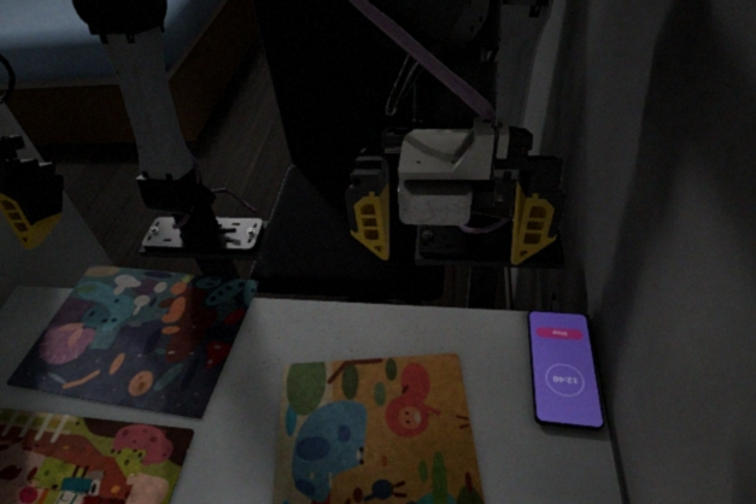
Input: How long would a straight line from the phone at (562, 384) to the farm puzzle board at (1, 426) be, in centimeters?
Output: 72.2
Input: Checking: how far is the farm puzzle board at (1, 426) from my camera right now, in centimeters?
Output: 68.8
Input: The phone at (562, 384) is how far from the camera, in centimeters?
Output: 61.3
